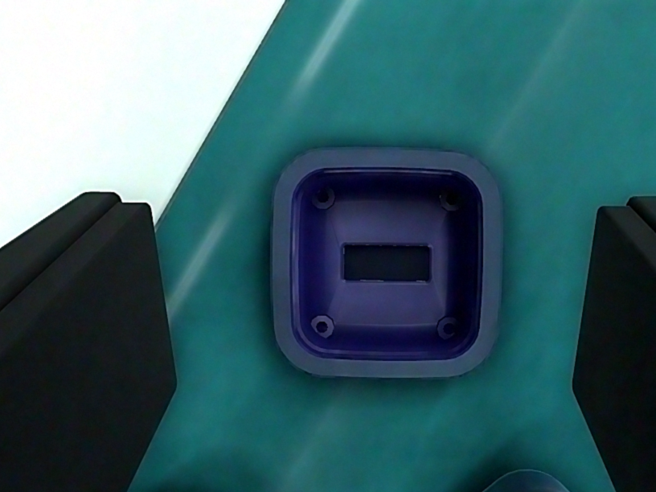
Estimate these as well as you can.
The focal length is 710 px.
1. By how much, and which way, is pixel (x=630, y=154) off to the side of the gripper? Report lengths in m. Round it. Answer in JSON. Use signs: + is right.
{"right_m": 0.04}
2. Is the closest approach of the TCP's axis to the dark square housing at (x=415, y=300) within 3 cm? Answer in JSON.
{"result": true}
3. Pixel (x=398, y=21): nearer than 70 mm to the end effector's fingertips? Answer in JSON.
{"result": true}
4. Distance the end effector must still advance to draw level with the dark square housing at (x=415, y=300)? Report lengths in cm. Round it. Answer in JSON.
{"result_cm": 3}
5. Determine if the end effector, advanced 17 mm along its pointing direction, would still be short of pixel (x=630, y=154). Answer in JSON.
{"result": true}
